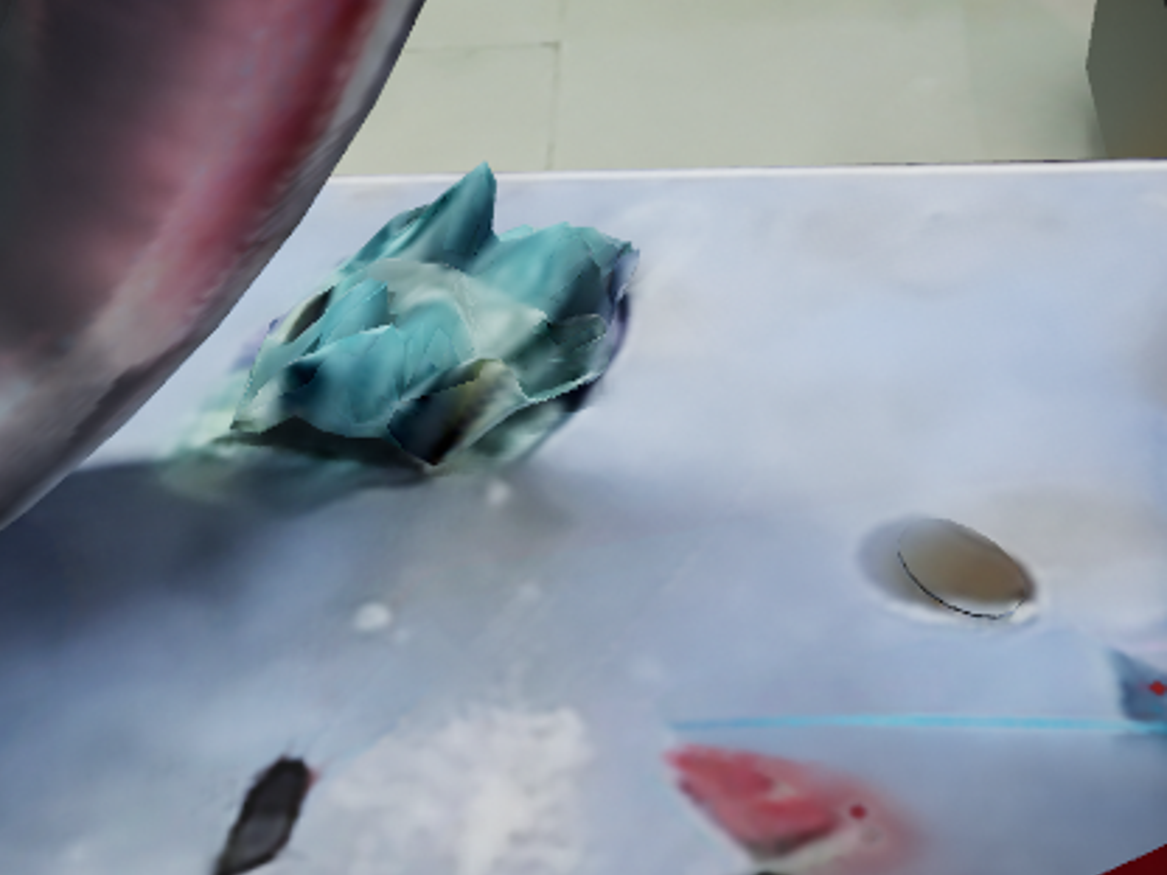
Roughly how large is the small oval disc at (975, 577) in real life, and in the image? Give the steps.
True size ≈ 3.7 cm
Endpoints: (904, 530), (1018, 606)
Size in the image = √((1018 - 904)² + (606 - 530)²) = 137 px
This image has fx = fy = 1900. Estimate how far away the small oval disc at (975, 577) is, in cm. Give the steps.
Distance from the camera = focal length · true size / size in the image = 1900 · 3.7 / 137 = 51.3 cm
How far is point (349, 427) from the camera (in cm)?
56.6
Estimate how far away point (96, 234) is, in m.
0.41
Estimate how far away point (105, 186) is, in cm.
40.3
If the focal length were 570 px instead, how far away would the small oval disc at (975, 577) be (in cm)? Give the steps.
Distance from the camera = focal length · true size / size in the image = 570 · 3.7 / 137 = 15.4 cm
